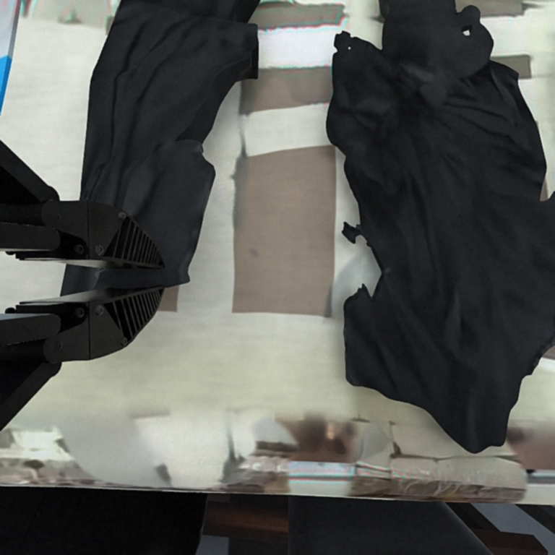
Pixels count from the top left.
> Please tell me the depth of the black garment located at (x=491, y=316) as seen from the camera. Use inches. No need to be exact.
About 9in.
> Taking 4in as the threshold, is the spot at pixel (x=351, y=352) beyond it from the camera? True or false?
True.
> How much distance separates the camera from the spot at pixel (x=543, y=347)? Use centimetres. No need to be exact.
It's roughly 23cm from the lens.
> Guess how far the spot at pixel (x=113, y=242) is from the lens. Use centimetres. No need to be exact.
13cm from the camera.
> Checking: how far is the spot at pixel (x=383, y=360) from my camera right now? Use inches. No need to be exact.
About 9in from the camera.
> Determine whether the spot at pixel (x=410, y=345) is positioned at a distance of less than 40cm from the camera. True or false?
True.
